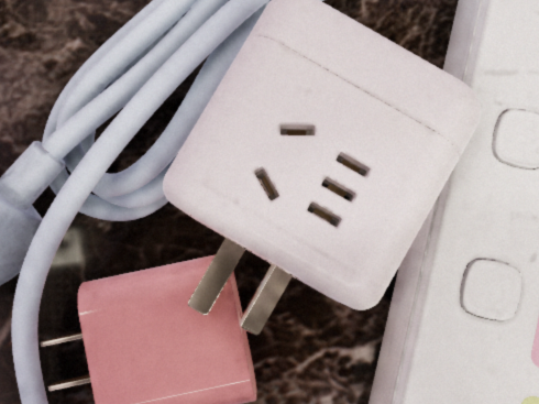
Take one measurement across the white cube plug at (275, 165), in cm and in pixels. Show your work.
Actual size ≈ 5.5 cm
Edges: (197, 121), (412, 243)
Size in the image = √((412 − 197)² + (243 − 121)²) = 247 px
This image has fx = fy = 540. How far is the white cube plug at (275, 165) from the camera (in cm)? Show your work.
Depth = focal length × actual size ÷ size in the image = 540 × 5.5 ÷ 247 = 12.0 cm
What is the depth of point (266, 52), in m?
0.120
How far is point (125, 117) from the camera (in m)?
0.144
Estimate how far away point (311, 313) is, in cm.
17.4
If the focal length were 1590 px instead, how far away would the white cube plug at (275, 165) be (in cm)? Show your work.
Depth = focal length × actual size ÷ size in the image = 1590 × 5.5 ÷ 247 = 35.4 cm
